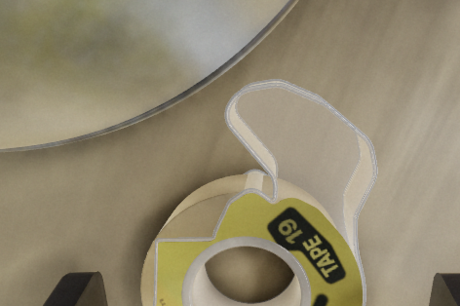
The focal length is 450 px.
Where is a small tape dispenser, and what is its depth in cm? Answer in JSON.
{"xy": [299, 132], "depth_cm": 9.3}
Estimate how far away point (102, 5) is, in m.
0.032
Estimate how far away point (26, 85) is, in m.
0.037
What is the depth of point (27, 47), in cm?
3.1
